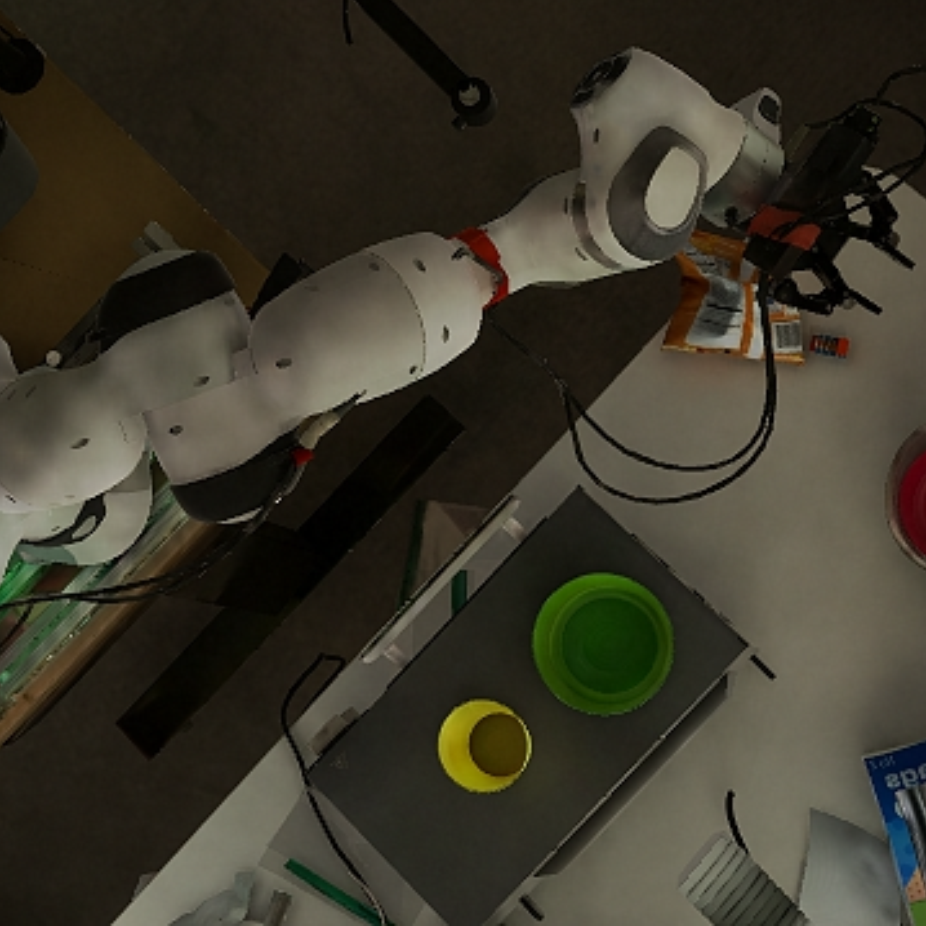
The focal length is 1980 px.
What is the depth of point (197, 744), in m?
2.798
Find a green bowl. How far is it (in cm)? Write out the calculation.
Pixel: (599, 653)
Opposite edges: (531, 643), (673, 643)
Span in the image = 673 - 531 = 142 px
Actual span: about 12.1 cm
Depth = focal length * actual span / span in the image = 1980 * 12.1 / 142 = 168.7 cm
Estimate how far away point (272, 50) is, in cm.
295.4
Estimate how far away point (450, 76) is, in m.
1.603
